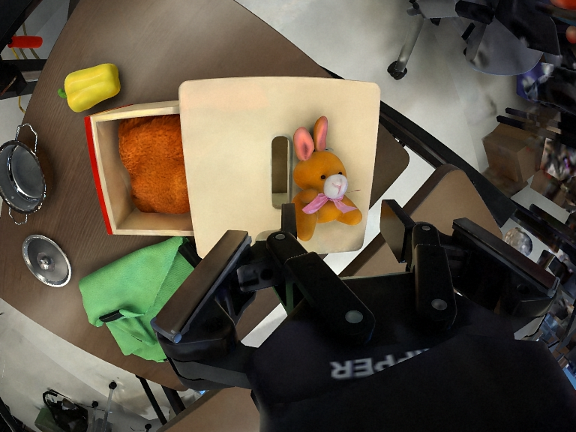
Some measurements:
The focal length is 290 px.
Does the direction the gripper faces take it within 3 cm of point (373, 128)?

no

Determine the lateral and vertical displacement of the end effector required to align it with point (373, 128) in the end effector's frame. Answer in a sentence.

To center point (373, 128) on the tool axis, the gripper moves 3.7 cm right and 4.2 cm up.

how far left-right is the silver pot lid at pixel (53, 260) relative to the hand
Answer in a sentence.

Centering the tool tip on the silver pot lid at pixel (53, 260) calls for a sideways translation of 38.3 cm left.

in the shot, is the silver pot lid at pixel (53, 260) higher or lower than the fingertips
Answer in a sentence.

The silver pot lid at pixel (53, 260) is lower in the shot.

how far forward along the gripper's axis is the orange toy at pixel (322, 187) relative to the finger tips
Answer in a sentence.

The approach depth from the fingertips to the orange toy at pixel (322, 187) is about 3.1 cm.

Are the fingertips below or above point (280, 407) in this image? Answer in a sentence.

The fingertips appear above point (280, 407) in the image.

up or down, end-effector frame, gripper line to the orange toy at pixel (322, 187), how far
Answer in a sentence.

The TCP, moving up or down in the tool frame to center on the orange toy at pixel (322, 187), needs to go 0.4 cm up.

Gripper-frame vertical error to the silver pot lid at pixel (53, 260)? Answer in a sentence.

The TCP, moving up or down in the end effector's frame to center on the silver pot lid at pixel (53, 260), needs to go 13.3 cm down.

